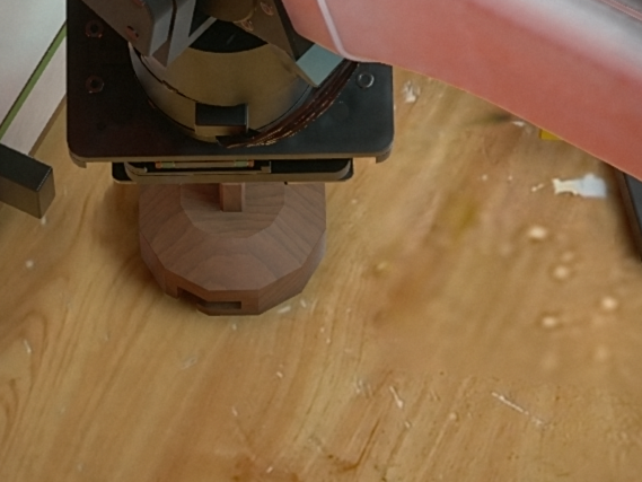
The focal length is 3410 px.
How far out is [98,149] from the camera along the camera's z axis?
3.463ft

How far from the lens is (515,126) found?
49.77 inches

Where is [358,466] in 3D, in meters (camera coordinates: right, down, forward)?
(0.013, 0.079, 1.201)

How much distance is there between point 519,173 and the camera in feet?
4.119

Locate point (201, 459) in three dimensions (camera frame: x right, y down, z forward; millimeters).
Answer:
(-42, 77, 1201)

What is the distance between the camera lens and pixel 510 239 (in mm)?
1243

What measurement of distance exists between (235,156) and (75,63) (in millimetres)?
58

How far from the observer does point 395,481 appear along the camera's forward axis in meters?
1.199

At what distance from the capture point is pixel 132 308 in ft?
4.027

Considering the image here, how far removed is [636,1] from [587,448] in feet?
1.363

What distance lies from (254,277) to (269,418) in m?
0.050

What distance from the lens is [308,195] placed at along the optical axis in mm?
1220

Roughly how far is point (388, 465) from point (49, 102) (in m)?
0.184

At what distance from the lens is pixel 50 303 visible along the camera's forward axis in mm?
1228

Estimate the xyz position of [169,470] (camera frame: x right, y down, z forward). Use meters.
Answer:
(-0.053, 0.081, 1.199)

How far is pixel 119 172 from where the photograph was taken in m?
1.084

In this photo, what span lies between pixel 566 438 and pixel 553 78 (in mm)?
391

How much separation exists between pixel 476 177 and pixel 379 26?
1.263 feet
